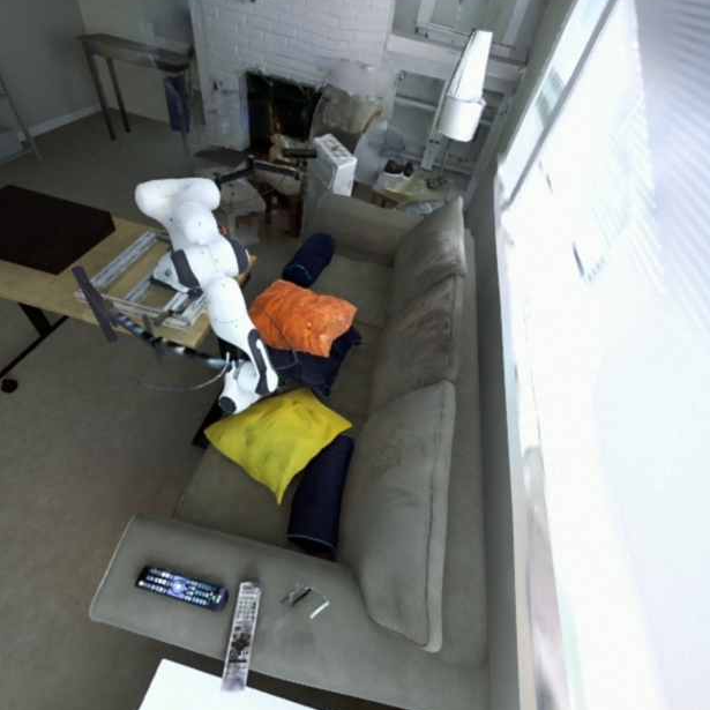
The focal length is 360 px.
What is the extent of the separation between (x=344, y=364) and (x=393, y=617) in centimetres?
105.9

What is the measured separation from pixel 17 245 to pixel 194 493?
44.47 inches

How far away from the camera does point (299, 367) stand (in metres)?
1.487

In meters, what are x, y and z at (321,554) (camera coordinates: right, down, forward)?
(-0.110, 0.653, 1.184)

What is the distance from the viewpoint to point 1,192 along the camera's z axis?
150.7 cm

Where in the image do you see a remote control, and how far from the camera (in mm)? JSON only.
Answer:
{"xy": [240, 637], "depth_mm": 793}

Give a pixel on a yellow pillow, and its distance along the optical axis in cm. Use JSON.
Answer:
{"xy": [281, 420], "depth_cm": 129.5}

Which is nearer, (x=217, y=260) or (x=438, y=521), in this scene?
(x=438, y=521)

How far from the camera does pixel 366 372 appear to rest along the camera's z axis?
169.9cm

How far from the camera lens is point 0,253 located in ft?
4.436

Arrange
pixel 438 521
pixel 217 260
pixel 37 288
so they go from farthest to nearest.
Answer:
pixel 37 288 → pixel 217 260 → pixel 438 521

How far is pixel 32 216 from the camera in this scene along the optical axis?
1.443m

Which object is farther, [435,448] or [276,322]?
[276,322]

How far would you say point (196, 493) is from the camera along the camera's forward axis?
120.4 cm

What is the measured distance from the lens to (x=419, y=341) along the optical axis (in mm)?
1401

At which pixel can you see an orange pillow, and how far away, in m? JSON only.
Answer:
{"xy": [293, 305], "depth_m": 1.420}

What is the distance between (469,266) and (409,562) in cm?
150.7

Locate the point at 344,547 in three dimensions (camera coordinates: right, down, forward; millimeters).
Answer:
(-31, 565, 1062)

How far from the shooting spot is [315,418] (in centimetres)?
130.9

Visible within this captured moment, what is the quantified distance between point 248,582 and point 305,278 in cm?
140.6
